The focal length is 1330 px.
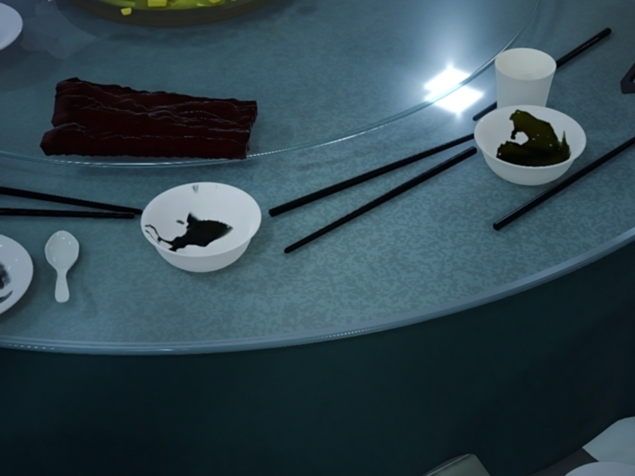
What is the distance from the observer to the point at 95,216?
137.6cm

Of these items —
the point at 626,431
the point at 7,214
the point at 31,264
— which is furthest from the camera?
the point at 626,431

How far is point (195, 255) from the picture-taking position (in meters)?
1.263

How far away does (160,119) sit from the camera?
1.433 m

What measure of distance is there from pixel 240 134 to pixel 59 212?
0.206 metres

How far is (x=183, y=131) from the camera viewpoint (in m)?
1.420

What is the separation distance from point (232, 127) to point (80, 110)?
0.166m

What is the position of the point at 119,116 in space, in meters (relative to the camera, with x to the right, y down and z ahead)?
(-0.213, -0.131, 1.433)

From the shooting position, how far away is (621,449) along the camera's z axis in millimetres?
1543

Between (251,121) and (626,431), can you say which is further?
(626,431)

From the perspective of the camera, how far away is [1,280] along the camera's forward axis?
4.255 feet

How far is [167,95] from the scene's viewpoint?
148.3cm

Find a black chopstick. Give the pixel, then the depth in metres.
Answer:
(79,201), 1.391 metres

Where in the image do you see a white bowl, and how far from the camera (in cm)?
(547, 134), 145.3 cm

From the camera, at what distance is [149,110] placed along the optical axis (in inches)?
57.58

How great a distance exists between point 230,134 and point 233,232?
0.128 m

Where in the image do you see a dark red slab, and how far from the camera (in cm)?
(218, 124), 143.7 cm

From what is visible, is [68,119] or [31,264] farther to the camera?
[68,119]

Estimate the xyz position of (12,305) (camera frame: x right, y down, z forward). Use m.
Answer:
(-0.285, 0.063, 1.247)

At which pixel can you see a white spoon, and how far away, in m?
(63, 253), 1.331 m

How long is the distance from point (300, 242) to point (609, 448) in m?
0.475
